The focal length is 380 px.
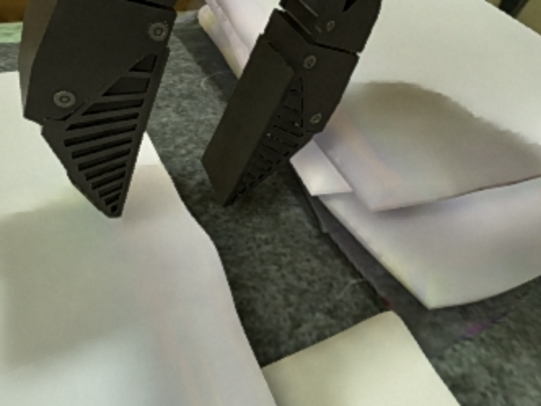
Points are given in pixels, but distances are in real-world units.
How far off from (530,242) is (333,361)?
0.126m

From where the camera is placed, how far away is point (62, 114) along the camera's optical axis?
0.091 meters

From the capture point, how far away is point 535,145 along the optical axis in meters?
0.193

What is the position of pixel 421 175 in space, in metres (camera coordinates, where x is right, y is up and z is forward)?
(0.066, 0.014, 0.163)

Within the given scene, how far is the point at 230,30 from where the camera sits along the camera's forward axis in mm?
241

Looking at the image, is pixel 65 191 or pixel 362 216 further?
pixel 362 216

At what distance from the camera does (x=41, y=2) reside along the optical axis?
0.257ft

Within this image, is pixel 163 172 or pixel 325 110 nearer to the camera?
pixel 325 110

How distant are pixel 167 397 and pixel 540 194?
20.9cm

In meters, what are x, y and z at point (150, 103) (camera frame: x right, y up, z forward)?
(-0.033, 0.028, 0.099)

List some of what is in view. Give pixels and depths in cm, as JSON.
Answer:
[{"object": "folded shirt", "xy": [460, 127], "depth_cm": 18.8}]

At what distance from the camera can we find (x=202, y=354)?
10.5cm

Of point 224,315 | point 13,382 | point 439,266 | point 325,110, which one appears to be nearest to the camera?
point 13,382

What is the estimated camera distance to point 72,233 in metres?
0.130

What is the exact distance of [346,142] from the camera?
0.164 meters

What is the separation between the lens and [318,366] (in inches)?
4.69

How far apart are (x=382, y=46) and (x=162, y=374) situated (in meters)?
0.210

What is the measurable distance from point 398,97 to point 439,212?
6.3 cm
